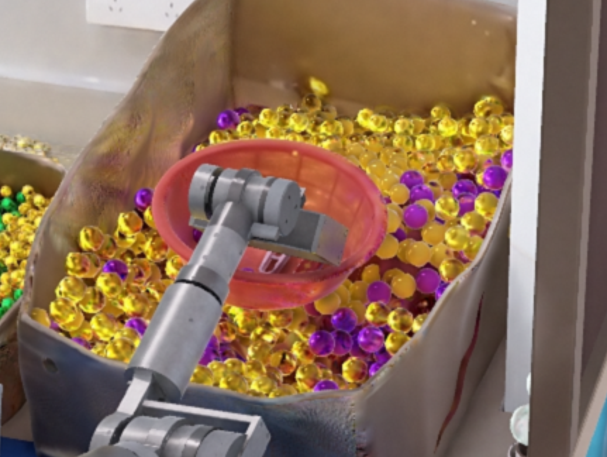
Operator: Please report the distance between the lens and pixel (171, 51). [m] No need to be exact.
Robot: 2.8
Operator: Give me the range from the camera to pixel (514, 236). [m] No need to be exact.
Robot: 2.5
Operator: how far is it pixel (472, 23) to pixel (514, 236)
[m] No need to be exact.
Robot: 0.4
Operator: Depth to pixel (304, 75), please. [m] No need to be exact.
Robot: 2.9
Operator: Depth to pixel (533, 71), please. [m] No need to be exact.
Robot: 2.4
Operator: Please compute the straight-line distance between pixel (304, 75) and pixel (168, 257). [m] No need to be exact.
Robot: 0.4
